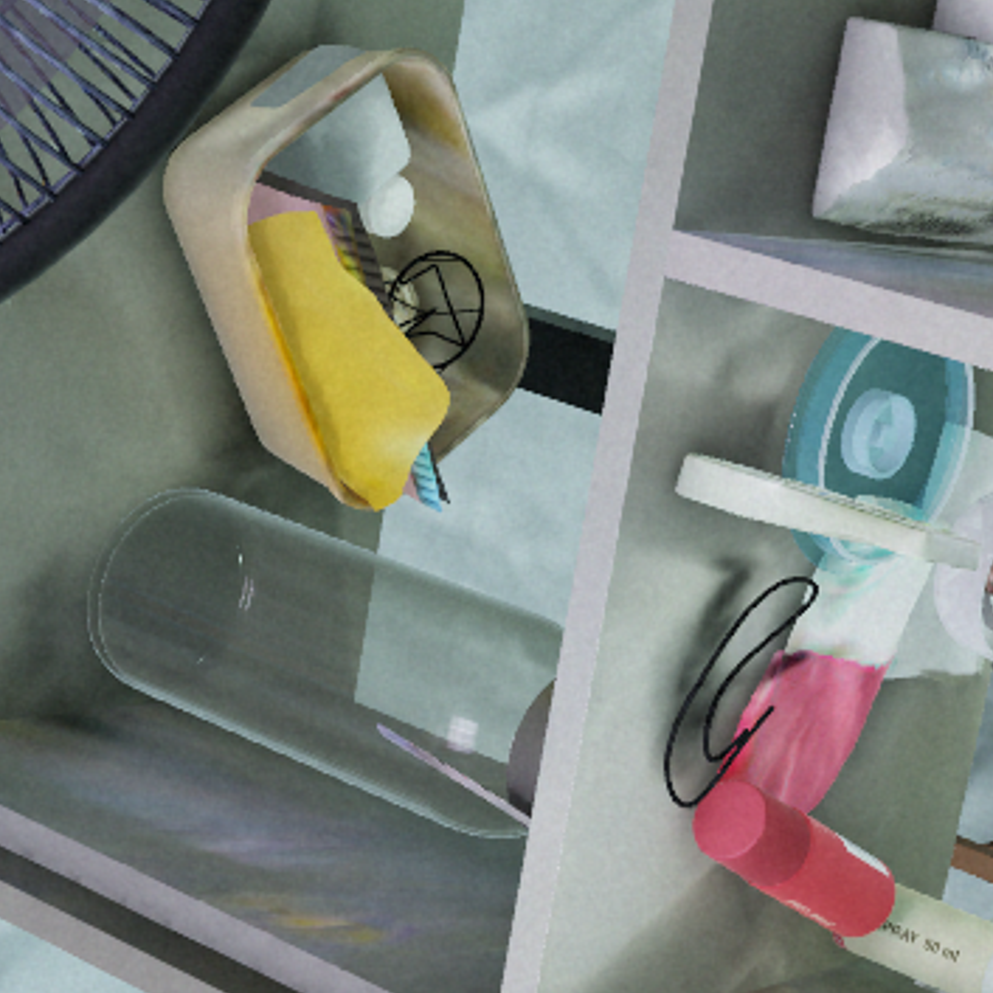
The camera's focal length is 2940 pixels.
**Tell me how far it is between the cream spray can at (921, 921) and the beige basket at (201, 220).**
roughly 0.46 m

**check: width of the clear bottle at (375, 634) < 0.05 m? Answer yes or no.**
No.

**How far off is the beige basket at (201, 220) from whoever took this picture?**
I'd estimate 1.34 m.

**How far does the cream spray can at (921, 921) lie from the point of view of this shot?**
I'd say 1.24 m.

